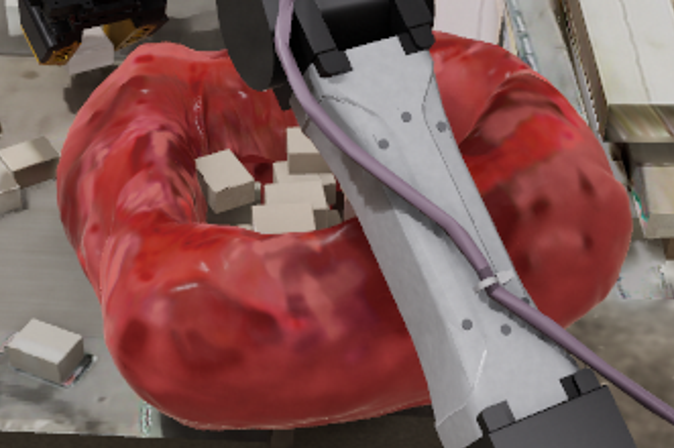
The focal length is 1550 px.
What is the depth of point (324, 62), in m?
0.727
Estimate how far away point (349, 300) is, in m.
0.836
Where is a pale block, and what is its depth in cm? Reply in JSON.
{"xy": [37, 351], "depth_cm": 92.0}
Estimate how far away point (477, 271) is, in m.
0.712
